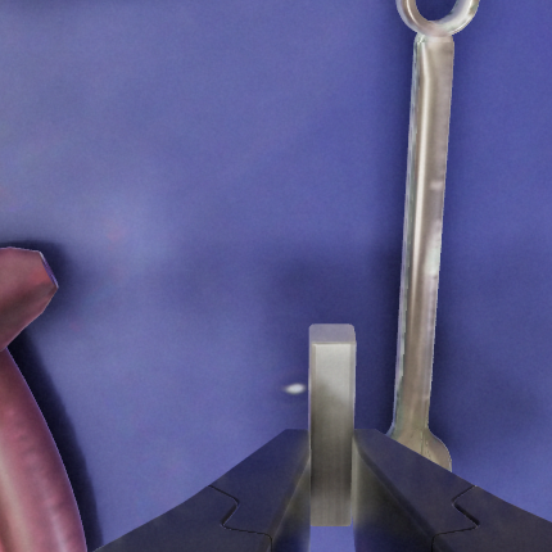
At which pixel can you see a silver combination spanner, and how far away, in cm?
(426, 222), 18.9 cm

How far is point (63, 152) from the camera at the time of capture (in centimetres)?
17.7

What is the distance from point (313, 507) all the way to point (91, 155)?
0.264 feet

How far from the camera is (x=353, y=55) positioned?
0.180m

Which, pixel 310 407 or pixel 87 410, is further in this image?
pixel 87 410

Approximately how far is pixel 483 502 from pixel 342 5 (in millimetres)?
107

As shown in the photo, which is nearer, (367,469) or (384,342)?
(367,469)

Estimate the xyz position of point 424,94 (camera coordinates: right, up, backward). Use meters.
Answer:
(0.030, 0.036, -0.179)

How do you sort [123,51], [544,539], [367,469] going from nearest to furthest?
[544,539], [367,469], [123,51]

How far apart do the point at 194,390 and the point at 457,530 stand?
112mm

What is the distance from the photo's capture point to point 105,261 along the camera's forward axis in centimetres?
18.7

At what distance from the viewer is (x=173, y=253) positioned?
0.618 feet

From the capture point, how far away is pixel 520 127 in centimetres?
19.1

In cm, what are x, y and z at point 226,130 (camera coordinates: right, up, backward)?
(-1.0, 2.9, -18.1)

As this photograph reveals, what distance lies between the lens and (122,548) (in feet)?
0.293

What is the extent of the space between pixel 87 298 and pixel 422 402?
0.078 m

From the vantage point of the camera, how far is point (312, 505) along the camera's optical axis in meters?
0.147

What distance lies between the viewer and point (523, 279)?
20.4 cm
